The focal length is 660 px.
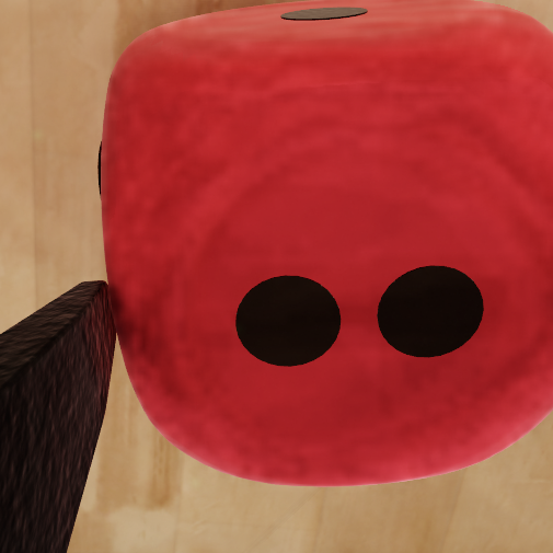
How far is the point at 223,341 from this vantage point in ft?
0.35

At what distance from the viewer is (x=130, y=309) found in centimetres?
10.4

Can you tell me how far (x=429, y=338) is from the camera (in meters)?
0.11

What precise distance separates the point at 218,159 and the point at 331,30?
0.03m

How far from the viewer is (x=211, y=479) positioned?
22.8 cm

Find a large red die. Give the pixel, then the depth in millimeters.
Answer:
[367, 221], 96 millimeters

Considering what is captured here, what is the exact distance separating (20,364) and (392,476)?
7.1 cm

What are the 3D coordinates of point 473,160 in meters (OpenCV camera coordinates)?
(0.028, -0.017, 0.092)

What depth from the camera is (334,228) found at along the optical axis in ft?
0.32

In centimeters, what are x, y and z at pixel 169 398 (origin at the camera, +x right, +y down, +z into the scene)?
(-1.8, 2.0, 11.2)

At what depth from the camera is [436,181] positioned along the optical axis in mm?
94

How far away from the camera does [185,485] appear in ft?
0.75

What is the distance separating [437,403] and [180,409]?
4.3cm

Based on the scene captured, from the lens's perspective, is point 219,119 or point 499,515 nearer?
point 219,119

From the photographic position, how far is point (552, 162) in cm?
9.5

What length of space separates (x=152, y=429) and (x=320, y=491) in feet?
0.20
